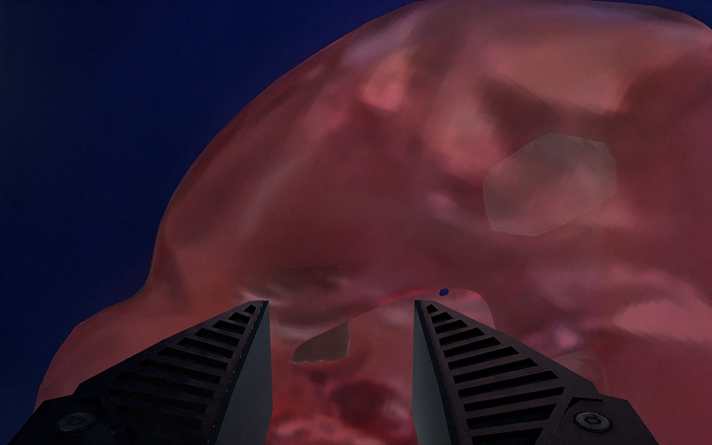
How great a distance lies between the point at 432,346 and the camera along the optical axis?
11.6 cm

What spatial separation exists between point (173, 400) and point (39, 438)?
19mm

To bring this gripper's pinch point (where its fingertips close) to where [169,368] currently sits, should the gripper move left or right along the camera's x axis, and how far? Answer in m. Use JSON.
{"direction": "left", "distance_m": 0.029}

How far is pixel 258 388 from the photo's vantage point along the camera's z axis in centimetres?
12.4

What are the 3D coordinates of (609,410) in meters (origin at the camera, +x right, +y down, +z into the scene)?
(0.039, 0.029, 0.095)

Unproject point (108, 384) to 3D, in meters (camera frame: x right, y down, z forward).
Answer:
(-0.040, 0.026, 0.102)

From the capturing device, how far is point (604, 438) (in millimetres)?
88

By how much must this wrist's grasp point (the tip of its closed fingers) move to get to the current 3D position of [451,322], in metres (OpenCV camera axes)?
(0.022, -0.010, -0.015)

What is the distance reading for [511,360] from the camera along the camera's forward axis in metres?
0.110

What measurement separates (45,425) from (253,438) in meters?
0.040

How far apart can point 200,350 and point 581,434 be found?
0.066m

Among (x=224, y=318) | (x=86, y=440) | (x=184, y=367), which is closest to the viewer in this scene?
(x=86, y=440)

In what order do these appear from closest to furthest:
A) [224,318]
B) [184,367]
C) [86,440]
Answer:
1. [86,440]
2. [184,367]
3. [224,318]

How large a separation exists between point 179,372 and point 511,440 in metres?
0.056

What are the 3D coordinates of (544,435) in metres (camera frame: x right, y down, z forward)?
(0.027, 0.030, 0.088)

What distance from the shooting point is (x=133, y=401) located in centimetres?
9.7

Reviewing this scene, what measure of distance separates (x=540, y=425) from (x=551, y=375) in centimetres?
1.8

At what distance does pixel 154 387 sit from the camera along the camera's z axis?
10.1cm

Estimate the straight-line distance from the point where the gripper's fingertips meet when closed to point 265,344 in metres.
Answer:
0.018

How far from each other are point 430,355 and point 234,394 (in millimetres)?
35

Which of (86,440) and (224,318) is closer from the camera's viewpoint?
(86,440)

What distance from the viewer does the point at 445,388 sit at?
3.97 inches

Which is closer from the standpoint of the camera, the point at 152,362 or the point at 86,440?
the point at 86,440

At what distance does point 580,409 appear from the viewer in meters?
0.095

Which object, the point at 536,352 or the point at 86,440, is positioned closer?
the point at 86,440

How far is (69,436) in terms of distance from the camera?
0.089m
